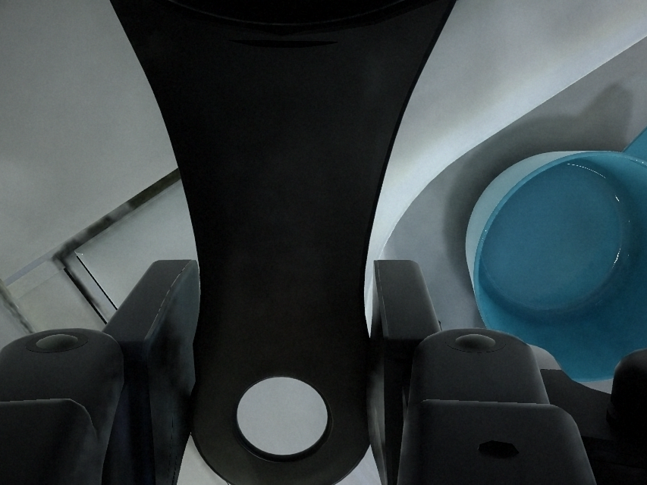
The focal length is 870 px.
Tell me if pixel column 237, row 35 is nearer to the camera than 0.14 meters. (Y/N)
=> Y.
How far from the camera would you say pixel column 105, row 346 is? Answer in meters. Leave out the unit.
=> 0.083
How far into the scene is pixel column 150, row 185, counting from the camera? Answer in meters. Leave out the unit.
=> 0.212
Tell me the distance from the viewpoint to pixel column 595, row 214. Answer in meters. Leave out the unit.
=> 0.406
